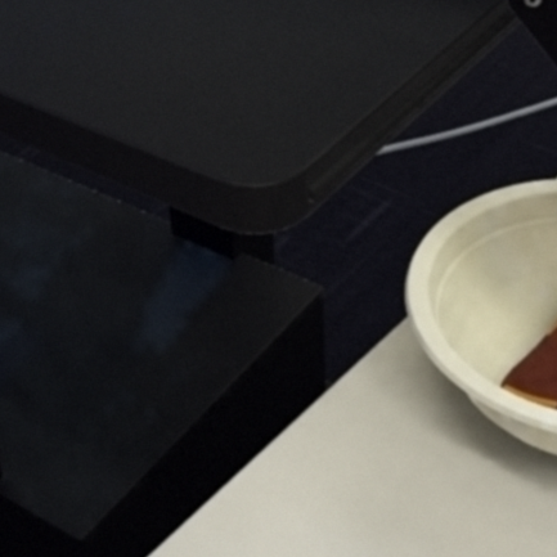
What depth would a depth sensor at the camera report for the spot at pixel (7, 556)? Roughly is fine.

1.2m

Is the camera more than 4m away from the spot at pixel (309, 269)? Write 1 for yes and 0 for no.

0

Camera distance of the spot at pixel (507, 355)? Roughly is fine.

0.6m

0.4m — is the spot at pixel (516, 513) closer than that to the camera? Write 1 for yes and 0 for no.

0

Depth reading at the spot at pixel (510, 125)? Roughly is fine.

2.0m

